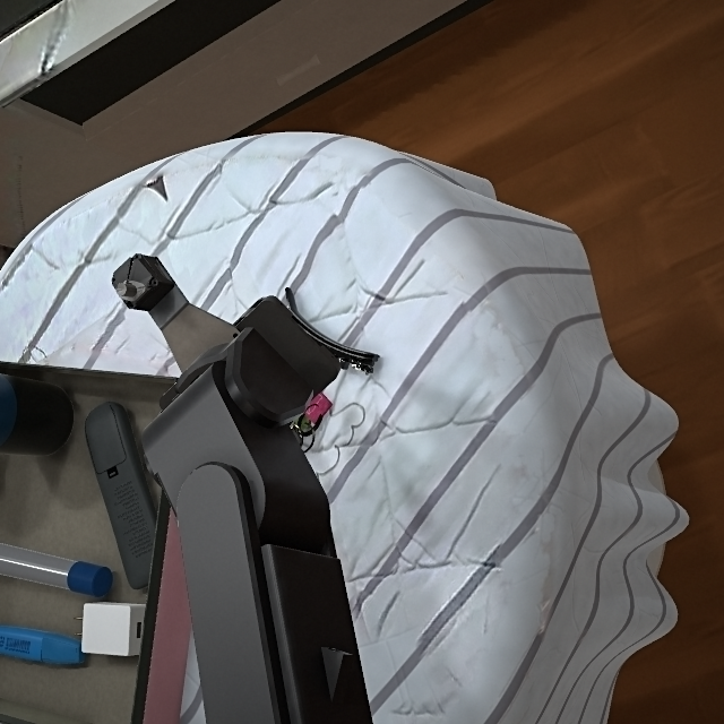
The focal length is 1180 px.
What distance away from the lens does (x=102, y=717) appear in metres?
0.96

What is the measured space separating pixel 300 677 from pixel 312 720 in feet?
0.07

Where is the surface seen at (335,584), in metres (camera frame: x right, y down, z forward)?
(-0.014, 0.114, 0.605)

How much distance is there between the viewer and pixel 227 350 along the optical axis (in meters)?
0.67

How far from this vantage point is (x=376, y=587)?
858mm

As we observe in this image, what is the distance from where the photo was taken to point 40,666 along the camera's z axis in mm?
994

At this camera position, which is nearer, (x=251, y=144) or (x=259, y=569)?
(x=259, y=569)

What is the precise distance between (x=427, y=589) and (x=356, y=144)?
353mm

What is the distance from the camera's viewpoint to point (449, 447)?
843mm

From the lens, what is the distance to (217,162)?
0.98 metres

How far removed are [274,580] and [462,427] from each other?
11.95 inches

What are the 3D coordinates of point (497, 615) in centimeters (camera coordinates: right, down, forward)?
(9.3, 17.5, 81.1)

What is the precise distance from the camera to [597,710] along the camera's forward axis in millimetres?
1012

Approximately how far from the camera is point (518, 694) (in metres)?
0.82

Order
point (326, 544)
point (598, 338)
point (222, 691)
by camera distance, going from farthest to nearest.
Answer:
1. point (598, 338)
2. point (326, 544)
3. point (222, 691)

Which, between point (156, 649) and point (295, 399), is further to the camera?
point (156, 649)

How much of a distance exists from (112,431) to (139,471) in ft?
0.13
